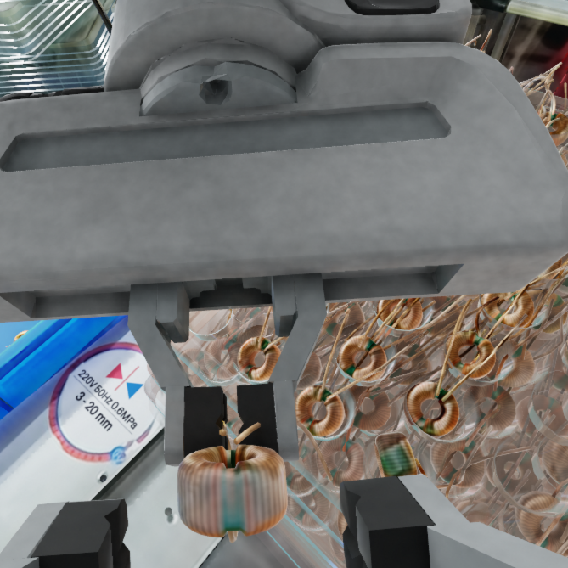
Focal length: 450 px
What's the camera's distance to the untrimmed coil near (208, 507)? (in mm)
82 millimetres

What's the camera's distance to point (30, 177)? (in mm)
130 millimetres

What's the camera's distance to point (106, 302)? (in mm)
146 millimetres

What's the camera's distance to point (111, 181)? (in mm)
130 millimetres

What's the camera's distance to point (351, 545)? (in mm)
82 millimetres

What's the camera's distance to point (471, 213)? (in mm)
128 millimetres

